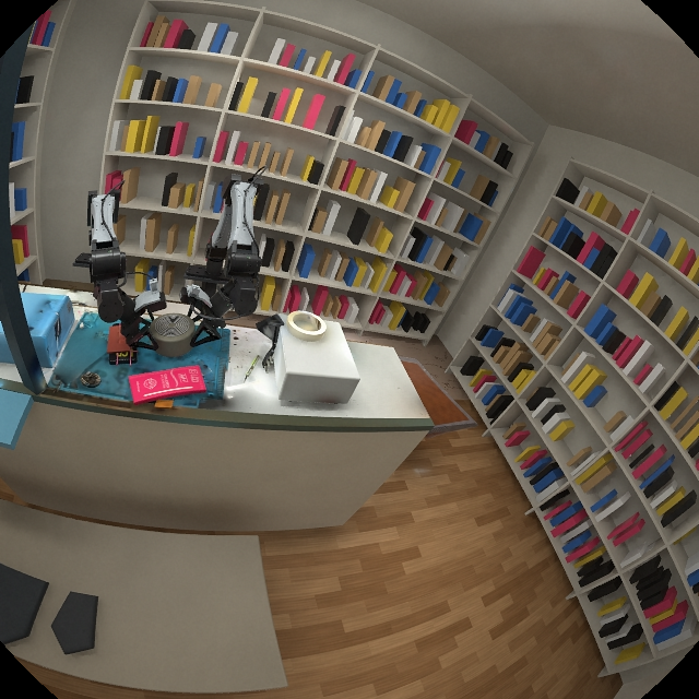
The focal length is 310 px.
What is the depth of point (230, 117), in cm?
149.6
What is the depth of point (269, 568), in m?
1.039
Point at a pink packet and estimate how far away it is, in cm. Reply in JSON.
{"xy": [175, 386], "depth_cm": 62.6}
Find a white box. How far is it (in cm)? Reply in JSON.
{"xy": [296, 358], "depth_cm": 71.2}
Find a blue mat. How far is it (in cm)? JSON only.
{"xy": [72, 359], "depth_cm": 55.8}
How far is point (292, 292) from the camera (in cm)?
237.9
